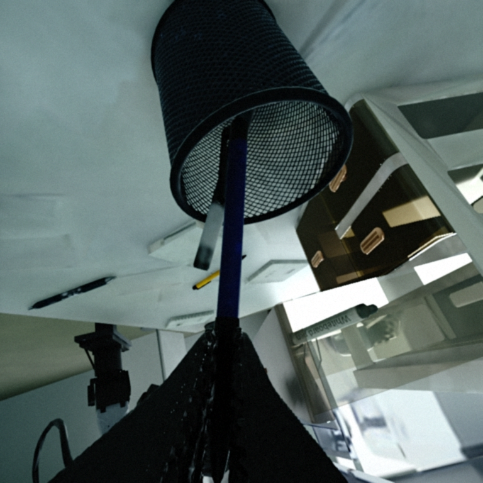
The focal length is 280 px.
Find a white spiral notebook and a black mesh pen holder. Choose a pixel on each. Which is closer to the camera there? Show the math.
White spiral notebook: at (202, 319), depth ≈ 74.4 cm
Black mesh pen holder: at (194, 65), depth ≈ 11.6 cm
Comparison: 11.6 < 74.4
Closer to the camera: black mesh pen holder
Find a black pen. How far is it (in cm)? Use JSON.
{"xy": [38, 305], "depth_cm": 40.0}
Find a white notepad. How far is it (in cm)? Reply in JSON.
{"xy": [283, 269], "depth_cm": 55.5}
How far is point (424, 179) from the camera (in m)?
0.187
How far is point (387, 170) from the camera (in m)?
0.202
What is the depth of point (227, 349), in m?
0.094
